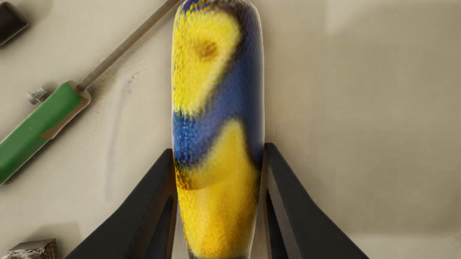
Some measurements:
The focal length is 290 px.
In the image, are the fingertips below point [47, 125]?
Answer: Yes.
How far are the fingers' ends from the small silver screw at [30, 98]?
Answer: The separation between the fingertips and the small silver screw at [30, 98] measures 73 millimeters.
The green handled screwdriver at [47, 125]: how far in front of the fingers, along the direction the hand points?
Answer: The forward distance from the fingertips along the tool axis to the green handled screwdriver at [47, 125] is 8 millimeters.
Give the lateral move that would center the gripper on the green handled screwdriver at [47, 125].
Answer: The lateral shift required before the jaws line up with the green handled screwdriver at [47, 125] is 62 millimeters to the left.
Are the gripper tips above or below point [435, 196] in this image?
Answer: In the image, the gripper tips are above point [435, 196].
